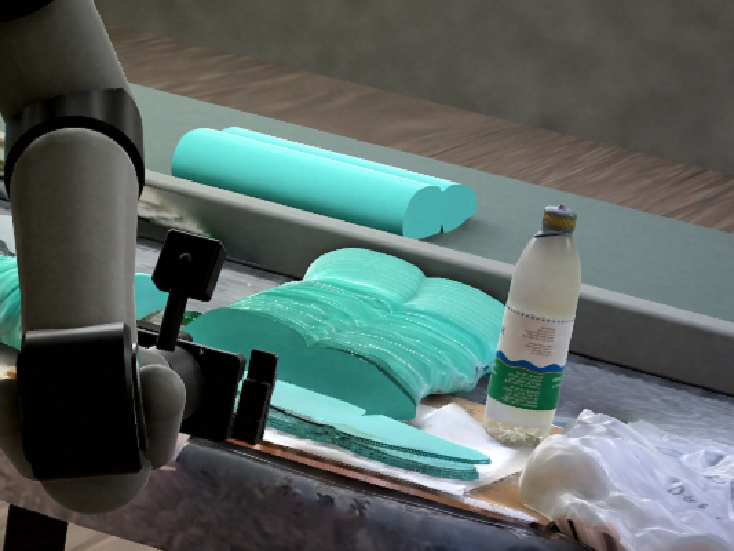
Which is the closer of the two, the translucent bottle @ [536, 280] or pixel [201, 104]?
Answer: The translucent bottle @ [536, 280].
At what distance from the camera does the brown cardboard sheet @ [504, 493] appear?
Answer: About 268cm.
Say the depth of pixel [380, 365].
Answer: About 286cm.
What distance separates pixel [470, 177] from the camera?
Answer: About 397cm.
